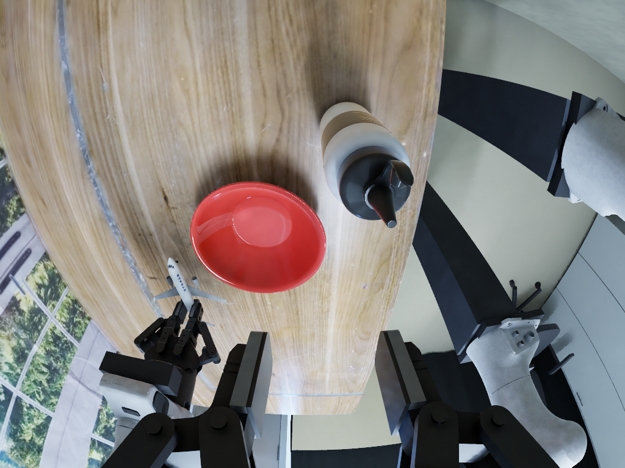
| the red bowl at [248, 249] camera distance | 38 centimetres |
| the white toy airplane at [172, 265] or the white bottle at [340, 136] in front | the white bottle |
| distance camera to pixel [366, 261] | 41 centimetres |
| sensor-to-pixel [105, 229] distance | 37 centimetres |
| pixel [141, 220] depth estimate | 36 centimetres |
| sensor-to-pixel [320, 154] distance | 31 centimetres |
| pixel [33, 129] z distance from camera | 26 centimetres |
| pixel [221, 193] distance from lens | 28 centimetres |
